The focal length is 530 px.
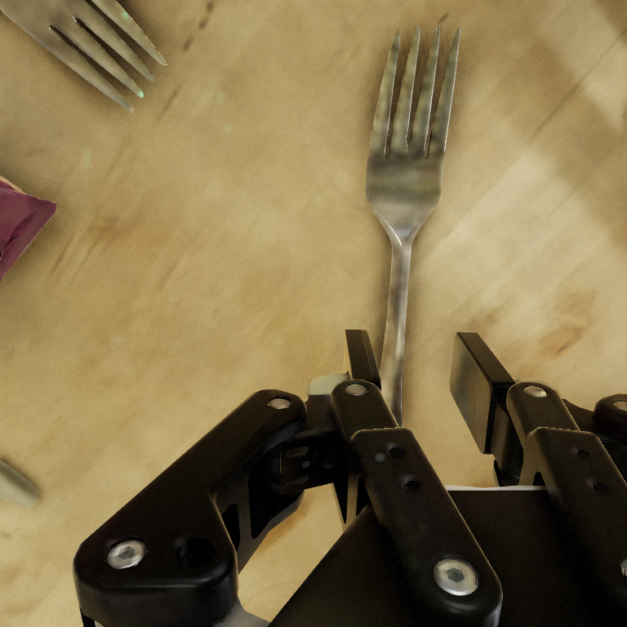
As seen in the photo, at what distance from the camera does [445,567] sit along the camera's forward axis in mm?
71

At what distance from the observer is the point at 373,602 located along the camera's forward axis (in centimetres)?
7.3

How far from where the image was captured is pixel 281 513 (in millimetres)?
118

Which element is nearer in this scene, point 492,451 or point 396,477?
point 396,477

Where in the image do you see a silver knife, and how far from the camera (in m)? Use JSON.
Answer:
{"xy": [10, 487], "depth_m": 0.226}

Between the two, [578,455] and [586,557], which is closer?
[586,557]

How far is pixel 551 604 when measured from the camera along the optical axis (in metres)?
0.073

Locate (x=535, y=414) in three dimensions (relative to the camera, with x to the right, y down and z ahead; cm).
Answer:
(4.8, 2.2, 11.5)

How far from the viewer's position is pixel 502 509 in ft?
0.299

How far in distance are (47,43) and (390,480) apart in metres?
0.165

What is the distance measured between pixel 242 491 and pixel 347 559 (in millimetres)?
28

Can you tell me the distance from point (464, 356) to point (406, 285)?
0.040 m

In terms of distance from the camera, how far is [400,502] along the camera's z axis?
83mm

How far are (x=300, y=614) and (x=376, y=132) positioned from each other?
0.145 m

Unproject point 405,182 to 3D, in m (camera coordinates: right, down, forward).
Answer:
(0.032, -0.046, 0.183)

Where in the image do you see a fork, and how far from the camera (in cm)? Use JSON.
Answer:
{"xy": [396, 197], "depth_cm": 18.4}

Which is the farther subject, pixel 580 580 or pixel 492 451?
pixel 492 451

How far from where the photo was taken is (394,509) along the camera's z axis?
3.20 inches

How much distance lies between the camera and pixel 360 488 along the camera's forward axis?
0.100 m
